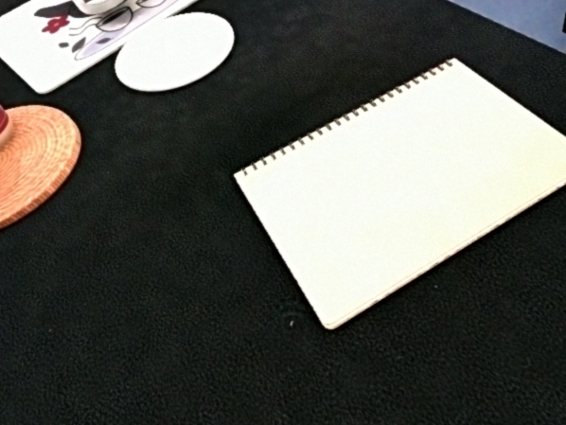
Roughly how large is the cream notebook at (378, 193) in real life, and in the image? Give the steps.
True size ≈ 21.4 cm
Edges: (280, 253), (524, 107)
Apparent size = √((524 - 280)² + (253 - 107)²) = 284 px
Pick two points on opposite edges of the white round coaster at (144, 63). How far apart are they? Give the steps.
True size ≈ 12.4 cm
Edges: (120, 79), (229, 24)
Apparent size = √((229 - 120)² + (79 - 24)²) = 122 px
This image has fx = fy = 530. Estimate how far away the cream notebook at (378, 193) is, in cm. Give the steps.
Depth = focal length · true size / apparent size = 530 · 21.4 / 284 = 39.9 cm
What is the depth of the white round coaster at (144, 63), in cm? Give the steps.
Depth = focal length · true size / apparent size = 530 · 12.4 / 122 = 53.9 cm
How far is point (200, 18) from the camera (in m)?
0.574
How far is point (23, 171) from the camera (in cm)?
46.1
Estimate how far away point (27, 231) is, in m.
0.428
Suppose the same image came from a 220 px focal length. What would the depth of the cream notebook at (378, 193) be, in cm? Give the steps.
Depth = focal length · true size / apparent size = 220 · 21.4 / 284 = 16.6 cm
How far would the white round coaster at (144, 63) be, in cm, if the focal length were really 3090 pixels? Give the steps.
Depth = focal length · true size / apparent size = 3090 · 12.4 / 122 = 314.1 cm
